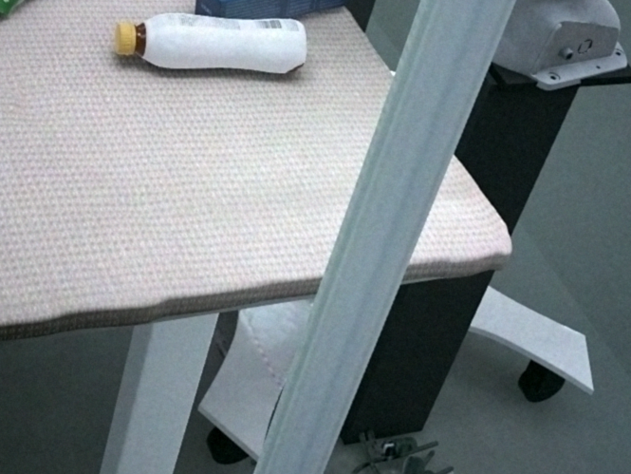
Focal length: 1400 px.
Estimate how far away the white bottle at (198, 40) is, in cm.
160.5
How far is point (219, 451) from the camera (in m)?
2.06
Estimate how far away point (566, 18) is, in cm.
170.6
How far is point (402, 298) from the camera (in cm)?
197.3
